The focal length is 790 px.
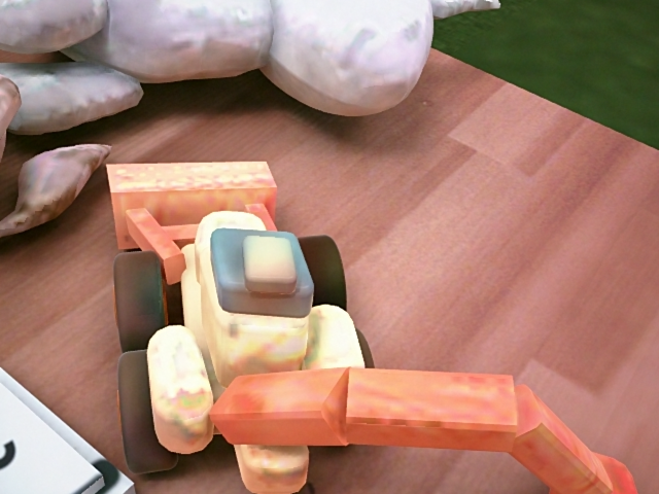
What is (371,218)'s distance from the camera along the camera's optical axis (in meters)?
0.314

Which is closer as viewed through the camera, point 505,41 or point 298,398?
point 298,398

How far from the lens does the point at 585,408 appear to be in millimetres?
259

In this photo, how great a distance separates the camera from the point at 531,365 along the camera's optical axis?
269 millimetres

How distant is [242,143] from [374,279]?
0.092 m

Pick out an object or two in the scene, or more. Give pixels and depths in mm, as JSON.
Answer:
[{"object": "toy excavator", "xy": [253, 282], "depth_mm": 186}]

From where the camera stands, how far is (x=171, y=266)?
0.246 metres

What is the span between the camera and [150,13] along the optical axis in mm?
301

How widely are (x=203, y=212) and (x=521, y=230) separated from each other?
0.420ft

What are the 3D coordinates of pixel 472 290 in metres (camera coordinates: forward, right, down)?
(0.291, 0.052, 0.016)

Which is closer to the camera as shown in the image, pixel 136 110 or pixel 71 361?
pixel 71 361

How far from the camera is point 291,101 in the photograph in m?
0.365

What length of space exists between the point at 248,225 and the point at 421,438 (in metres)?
0.096

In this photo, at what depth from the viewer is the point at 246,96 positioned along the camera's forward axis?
1.197 ft

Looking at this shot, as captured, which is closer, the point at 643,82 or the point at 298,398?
the point at 298,398

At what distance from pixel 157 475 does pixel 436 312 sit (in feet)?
0.366

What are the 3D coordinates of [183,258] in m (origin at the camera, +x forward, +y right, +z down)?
(0.247, -0.045, 0.004)

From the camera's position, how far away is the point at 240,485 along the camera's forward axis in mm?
229
